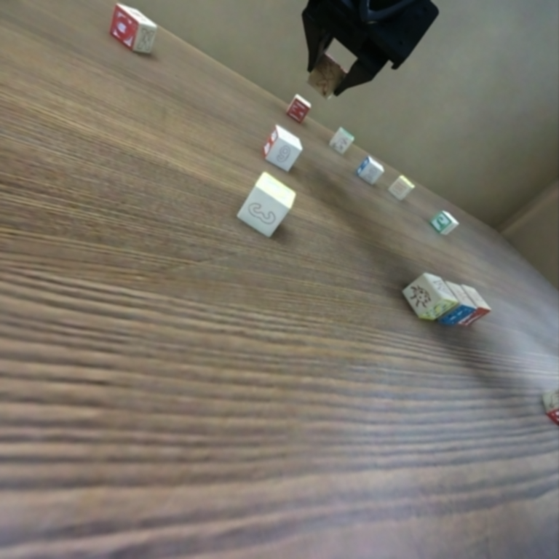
Q1. Give the depth of point [329, 103] relative to the camera. (Unit: inches) A rough figure will do.
A1. 24 inches.

Q2. Checking: how far is the white block @ [132, 25] from my camera right now in inches? A rough figure will do.
A2. 13 inches.

Q3. How far is point [468, 341] from me, looking through this camera in inches? A rough figure will do.
A3. 13 inches.

